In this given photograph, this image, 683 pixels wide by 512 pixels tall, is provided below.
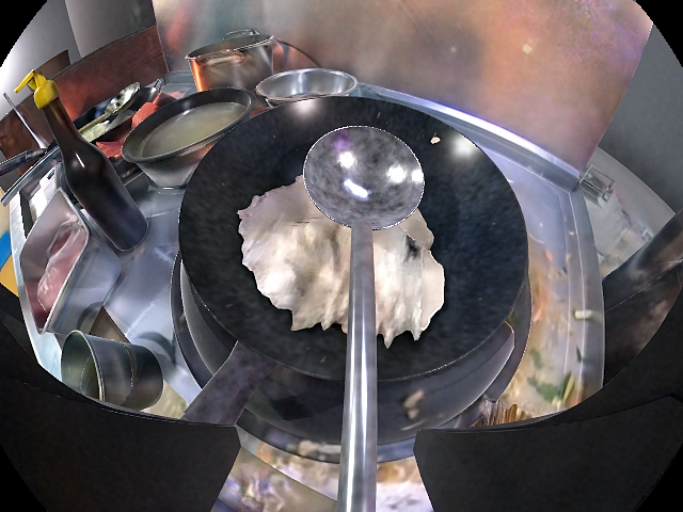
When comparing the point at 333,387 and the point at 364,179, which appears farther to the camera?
the point at 364,179

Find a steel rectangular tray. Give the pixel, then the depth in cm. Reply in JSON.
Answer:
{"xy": [85, 299], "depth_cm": 24.5}

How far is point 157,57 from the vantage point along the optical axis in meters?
0.726

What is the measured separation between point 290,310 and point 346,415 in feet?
0.401

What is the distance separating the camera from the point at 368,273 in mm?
201

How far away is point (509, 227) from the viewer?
0.853ft

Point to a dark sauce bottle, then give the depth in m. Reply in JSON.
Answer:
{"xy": [96, 177], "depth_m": 0.234}

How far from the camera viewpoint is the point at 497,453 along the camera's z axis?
34 millimetres

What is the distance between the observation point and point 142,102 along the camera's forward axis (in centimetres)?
55.1

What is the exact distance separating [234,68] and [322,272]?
518 millimetres

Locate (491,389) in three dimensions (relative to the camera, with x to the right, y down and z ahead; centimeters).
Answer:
(16.3, 14.6, 23.6)

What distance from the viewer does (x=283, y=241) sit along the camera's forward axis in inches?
11.30

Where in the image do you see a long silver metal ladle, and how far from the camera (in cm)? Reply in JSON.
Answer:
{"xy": [336, 177], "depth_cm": 29.2}

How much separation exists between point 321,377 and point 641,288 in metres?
0.686

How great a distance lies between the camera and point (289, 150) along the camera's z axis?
0.348 meters

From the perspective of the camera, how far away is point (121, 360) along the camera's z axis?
0.613 feet

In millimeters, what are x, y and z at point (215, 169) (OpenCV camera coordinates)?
(-147, -101, 279)

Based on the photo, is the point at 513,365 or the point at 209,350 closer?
the point at 209,350

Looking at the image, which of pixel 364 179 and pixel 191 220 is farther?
pixel 364 179

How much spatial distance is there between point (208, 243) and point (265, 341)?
11.8cm
